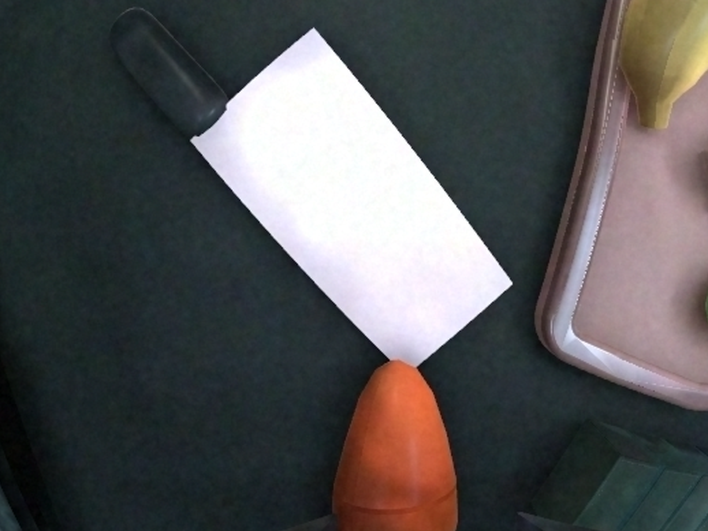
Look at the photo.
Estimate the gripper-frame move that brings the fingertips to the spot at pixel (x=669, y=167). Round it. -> 0.09 m to the right; 0.11 m up; 0.03 m forward
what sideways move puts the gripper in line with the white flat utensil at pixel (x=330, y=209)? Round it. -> 0.03 m to the left
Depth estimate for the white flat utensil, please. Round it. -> 0.13 m
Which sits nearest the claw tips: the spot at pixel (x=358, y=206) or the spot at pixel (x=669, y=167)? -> the spot at pixel (x=358, y=206)
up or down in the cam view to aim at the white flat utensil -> up
